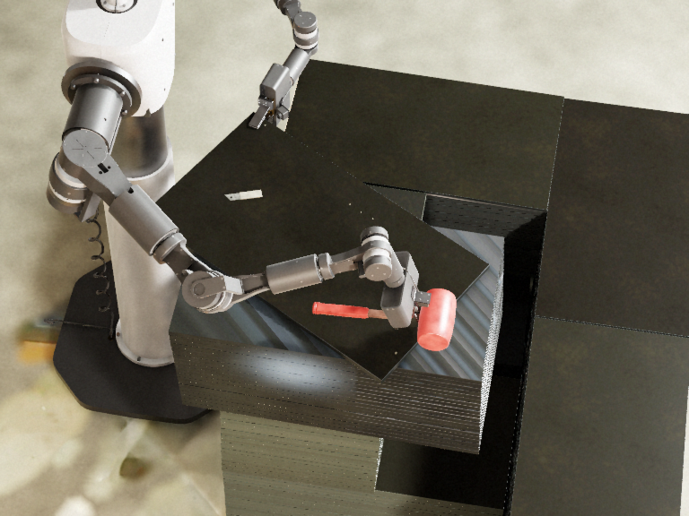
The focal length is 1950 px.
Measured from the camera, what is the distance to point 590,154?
495.6 centimetres

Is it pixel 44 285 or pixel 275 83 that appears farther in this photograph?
pixel 44 285

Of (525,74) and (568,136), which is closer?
(568,136)

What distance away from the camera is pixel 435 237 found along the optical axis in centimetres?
439.6

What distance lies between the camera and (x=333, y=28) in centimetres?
599.4

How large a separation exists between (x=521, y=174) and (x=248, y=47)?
4.384 ft

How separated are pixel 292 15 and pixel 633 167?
952 mm

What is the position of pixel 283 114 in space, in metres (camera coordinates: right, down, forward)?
(-0.142, -0.338, 4.589)

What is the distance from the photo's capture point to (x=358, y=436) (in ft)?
14.824

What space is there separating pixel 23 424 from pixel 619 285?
5.313ft

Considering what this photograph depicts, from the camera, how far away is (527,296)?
5.059m

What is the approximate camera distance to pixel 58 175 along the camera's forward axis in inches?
158.61

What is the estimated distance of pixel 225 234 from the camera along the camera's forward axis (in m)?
4.389

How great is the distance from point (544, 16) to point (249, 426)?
2.040 metres

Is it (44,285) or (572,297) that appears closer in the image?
(572,297)

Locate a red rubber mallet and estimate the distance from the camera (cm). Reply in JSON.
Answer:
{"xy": [433, 321], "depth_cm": 412.7}

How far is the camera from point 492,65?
591.4cm

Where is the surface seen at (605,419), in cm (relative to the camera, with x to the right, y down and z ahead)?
(60.0, 37.3, 450.3)
